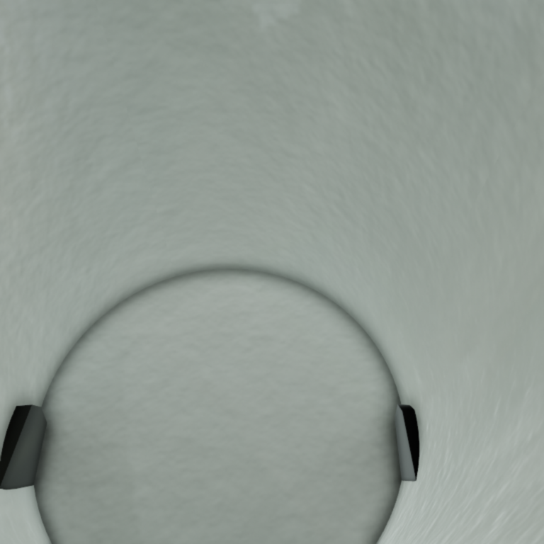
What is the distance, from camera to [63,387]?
0.101 meters

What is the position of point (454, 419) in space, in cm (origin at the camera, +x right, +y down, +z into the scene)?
(2.2, 1.8, 7.3)

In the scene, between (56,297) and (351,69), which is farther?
(56,297)

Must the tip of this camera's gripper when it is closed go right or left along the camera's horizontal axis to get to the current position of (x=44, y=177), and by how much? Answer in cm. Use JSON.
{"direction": "left", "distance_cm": 2.3}

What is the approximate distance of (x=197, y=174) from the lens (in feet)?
0.312

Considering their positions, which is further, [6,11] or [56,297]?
[56,297]

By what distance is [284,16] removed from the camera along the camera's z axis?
0.240 feet

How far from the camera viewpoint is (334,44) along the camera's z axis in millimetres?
73

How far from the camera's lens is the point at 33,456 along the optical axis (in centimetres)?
9.3

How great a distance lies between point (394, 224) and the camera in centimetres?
8.5

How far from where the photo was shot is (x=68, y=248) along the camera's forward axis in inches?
3.71

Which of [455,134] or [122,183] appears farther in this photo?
[122,183]

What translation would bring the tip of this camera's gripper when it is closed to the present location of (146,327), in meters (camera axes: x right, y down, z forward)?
(-0.014, -0.015, 0.004)

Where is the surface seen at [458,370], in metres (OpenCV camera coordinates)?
(0.023, 0.012, 0.075)

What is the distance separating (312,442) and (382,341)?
21 mm

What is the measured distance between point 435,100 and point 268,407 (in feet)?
0.181

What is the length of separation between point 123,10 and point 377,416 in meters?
0.070

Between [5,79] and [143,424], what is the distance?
55mm

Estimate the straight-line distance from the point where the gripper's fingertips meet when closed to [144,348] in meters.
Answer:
0.018

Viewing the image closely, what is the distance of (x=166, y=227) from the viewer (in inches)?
4.05

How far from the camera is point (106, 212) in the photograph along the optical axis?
0.312 feet

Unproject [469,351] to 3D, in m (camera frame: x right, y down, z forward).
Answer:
(0.024, 0.010, 0.072)

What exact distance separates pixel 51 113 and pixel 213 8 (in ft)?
0.083

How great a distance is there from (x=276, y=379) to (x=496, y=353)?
1.77 inches
